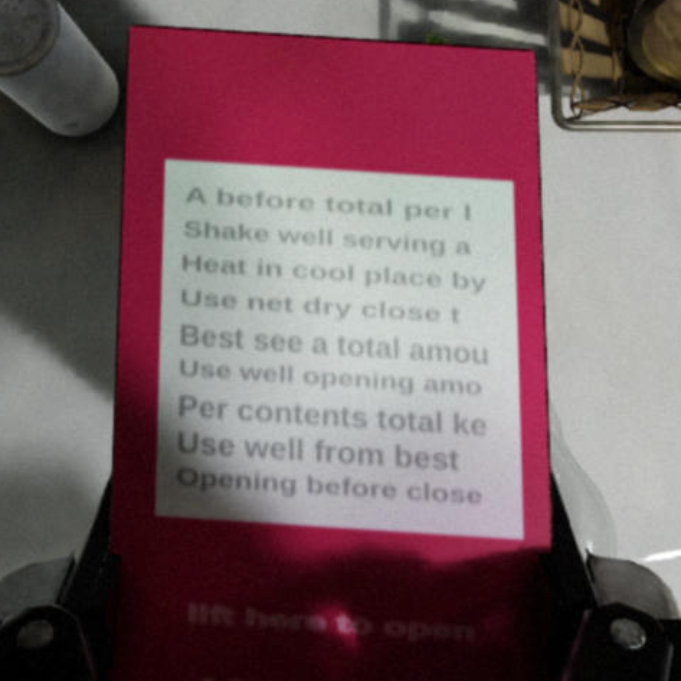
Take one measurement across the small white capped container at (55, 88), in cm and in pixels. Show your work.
Physical size ~ 4.0 cm
Opposite edges: (5, 93), (67, 13)
Size in the image = sqrt((67 - 5)**2 + (93 - 13)**2) = 101 px
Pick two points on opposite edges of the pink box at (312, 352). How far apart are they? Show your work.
Physical size ~ 6.6 cm
Opposite edges: (115, 352), (547, 352)
Size in the image = 547 - 115 = 432 px
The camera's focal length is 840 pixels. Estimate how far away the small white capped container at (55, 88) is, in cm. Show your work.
Depth = focal length * physical size / size in the image = 840 * 4.0 / 101 = 33.3 cm
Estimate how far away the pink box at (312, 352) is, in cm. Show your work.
Depth = focal length * physical size / size in the image = 840 * 6.6 / 432 = 12.8 cm
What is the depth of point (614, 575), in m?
0.12
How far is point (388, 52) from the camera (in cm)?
13.6
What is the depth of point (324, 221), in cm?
13.2
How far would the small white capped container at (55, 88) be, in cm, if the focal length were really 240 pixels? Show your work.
Depth = focal length * physical size / size in the image = 240 * 4.0 / 101 = 9.5 cm
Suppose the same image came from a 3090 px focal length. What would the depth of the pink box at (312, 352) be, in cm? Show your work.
Depth = focal length * physical size / size in the image = 3090 * 6.6 / 432 = 47.2 cm
